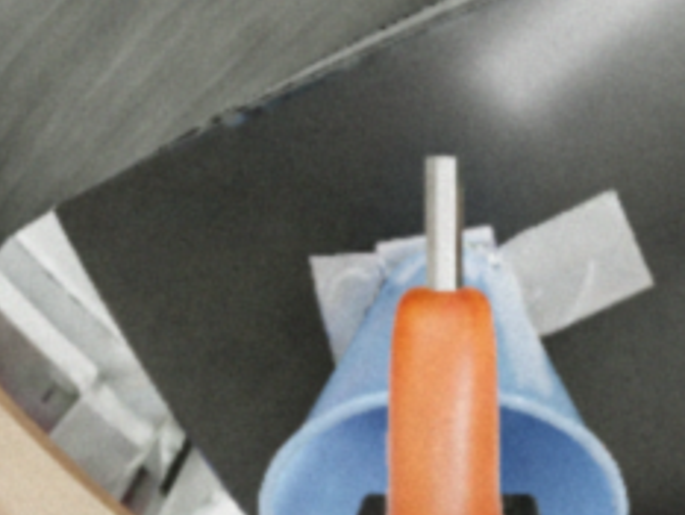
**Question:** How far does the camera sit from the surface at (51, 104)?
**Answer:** 1.32 metres

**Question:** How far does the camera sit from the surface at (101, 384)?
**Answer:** 1.24 metres

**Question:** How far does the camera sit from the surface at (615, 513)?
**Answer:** 0.16 metres

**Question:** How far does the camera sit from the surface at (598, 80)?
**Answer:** 0.25 metres

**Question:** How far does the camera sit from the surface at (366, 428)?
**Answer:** 0.25 metres

